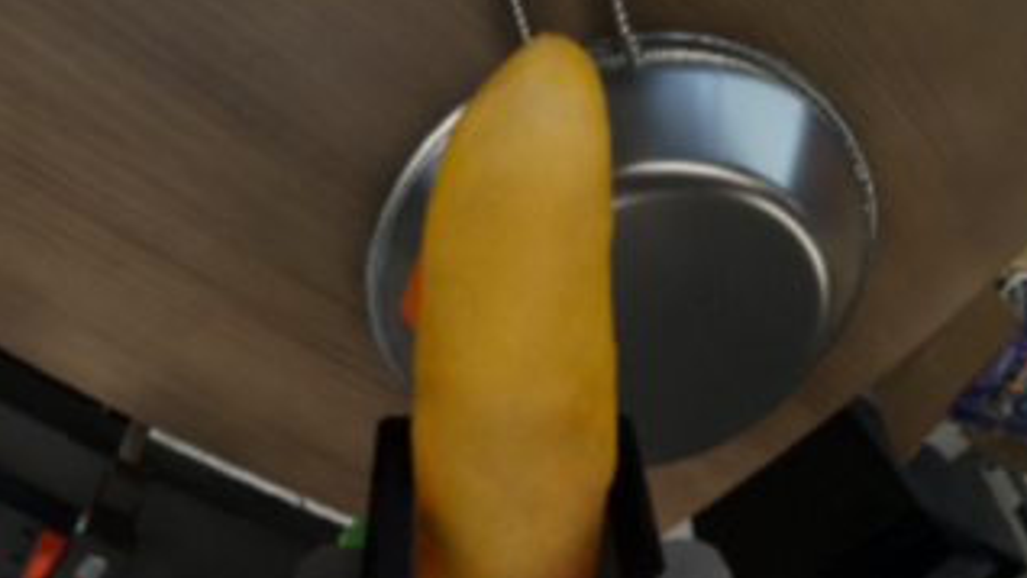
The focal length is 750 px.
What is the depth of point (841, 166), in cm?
16.2
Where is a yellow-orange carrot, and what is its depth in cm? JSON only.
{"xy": [537, 146], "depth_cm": 8.7}
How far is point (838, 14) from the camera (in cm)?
14.6
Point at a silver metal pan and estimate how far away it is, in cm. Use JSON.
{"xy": [773, 250], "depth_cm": 15.6}
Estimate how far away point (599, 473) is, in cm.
11.1
